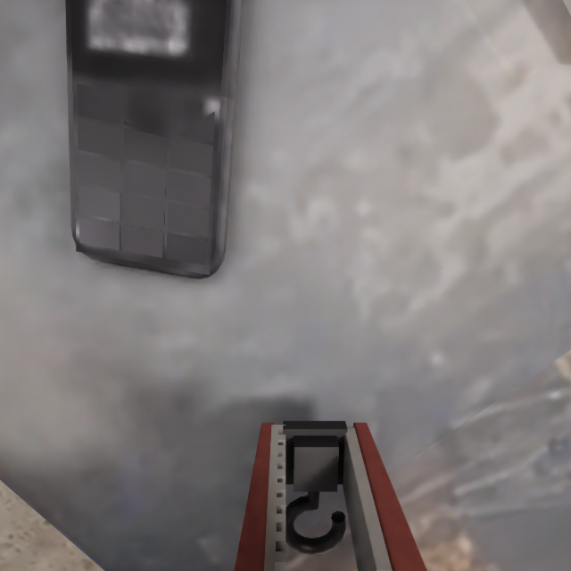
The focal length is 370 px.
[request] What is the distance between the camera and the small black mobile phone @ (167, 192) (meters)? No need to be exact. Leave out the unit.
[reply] 0.11
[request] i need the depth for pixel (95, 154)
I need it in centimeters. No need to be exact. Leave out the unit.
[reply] 11
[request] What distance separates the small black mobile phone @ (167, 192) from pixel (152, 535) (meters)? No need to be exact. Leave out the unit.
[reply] 0.14
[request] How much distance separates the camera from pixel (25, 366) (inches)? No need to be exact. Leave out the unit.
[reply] 5
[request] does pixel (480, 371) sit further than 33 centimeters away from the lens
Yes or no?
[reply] no
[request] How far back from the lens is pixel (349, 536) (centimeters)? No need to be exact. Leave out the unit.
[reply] 15
